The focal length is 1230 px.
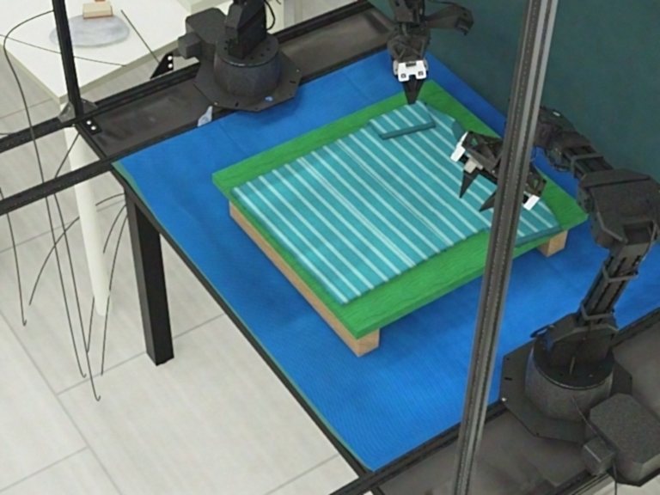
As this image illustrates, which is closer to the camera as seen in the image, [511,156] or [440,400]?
[511,156]

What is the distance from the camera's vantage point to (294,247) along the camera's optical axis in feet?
6.696

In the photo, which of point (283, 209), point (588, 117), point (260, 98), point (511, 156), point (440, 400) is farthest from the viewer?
point (260, 98)

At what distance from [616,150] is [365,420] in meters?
0.706

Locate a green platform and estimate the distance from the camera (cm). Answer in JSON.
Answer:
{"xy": [382, 307], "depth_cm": 195.7}

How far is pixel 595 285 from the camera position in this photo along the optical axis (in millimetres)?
1694

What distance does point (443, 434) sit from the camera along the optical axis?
1.884 metres

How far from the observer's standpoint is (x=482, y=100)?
247.9cm

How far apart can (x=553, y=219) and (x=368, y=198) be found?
31.6 cm

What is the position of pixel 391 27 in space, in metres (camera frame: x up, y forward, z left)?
(0.474, 2.651, -0.132)

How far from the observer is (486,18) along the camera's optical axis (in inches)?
94.20

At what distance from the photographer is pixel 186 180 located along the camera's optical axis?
2.298m

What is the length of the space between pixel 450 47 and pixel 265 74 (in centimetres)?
39.8

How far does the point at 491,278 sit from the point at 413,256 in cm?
73.1

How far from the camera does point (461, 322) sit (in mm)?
2063

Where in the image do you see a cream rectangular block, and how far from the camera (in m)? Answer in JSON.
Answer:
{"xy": [106, 11], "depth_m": 2.657}

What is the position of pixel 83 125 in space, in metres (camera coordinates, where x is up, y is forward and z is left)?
(0.238, 2.400, 0.479)

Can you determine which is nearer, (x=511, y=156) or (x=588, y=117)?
(x=511, y=156)

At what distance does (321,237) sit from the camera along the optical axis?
6.750 feet
